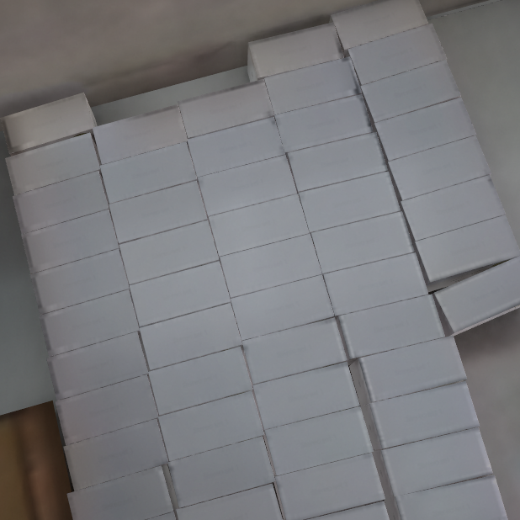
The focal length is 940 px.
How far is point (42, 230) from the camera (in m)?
1.05
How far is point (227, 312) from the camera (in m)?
1.01
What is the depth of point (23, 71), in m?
1.04
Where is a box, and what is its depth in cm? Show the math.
Location: (336, 74)
Opposite edges: (269, 97), (356, 75)
Size in the image = √((356 − 269)² + (97 − 75)²) = 90 px
True size ≈ 10.2 cm
Distance = focal length × true size / size in the image = 940 × 10.2 / 90 = 106.5 cm
